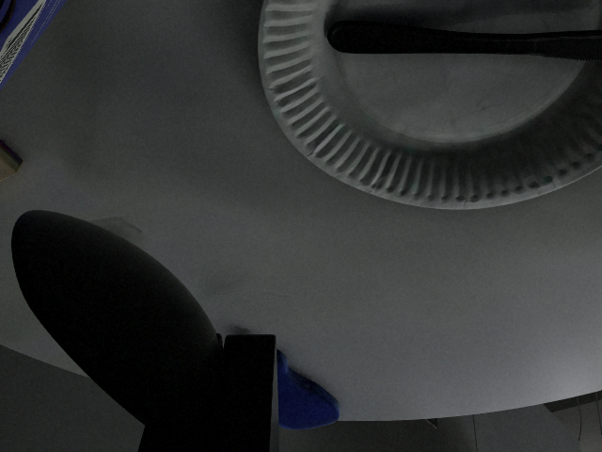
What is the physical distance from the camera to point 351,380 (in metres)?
0.619

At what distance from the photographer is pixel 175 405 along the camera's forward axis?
0.221ft

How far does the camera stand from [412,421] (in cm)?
170.3

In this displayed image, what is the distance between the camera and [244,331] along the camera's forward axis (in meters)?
0.578

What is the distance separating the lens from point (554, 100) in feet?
1.266

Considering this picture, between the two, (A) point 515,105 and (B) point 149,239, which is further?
(B) point 149,239

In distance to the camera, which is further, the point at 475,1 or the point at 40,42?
the point at 40,42

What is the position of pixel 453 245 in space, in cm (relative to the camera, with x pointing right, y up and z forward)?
(11.1, -1.4, 48.0)

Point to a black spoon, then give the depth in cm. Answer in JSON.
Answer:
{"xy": [151, 358], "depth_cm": 6.6}

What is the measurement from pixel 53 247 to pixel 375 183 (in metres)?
0.371

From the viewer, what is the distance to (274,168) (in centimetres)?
44.2

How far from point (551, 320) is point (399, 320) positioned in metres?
0.121

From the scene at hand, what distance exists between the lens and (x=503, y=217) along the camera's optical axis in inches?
18.00

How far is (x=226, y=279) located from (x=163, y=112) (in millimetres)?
162

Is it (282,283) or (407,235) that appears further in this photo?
(282,283)

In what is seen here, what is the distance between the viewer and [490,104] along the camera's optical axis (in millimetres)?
389

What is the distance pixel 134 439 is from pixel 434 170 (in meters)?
0.755

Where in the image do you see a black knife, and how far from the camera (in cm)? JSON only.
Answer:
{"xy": [380, 33], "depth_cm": 35.8}

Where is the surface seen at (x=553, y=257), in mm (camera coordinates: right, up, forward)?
(183, -23, 481)
